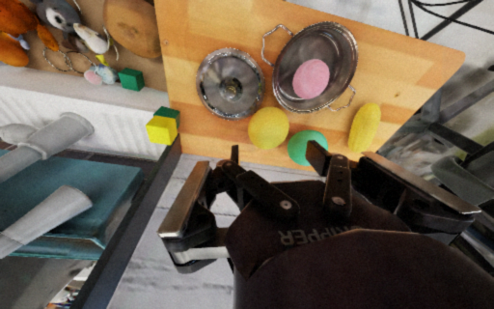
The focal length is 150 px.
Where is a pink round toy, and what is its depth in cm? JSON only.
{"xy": [305, 82], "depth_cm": 17.1}
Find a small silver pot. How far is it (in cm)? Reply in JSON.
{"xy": [329, 48], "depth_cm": 18.9}
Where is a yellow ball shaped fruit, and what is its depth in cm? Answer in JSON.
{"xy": [275, 129], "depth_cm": 20.2}
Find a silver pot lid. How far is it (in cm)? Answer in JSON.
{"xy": [222, 73], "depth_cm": 20.6}
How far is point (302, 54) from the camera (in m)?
0.193
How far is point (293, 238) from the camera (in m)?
0.062
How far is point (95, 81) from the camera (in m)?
0.265
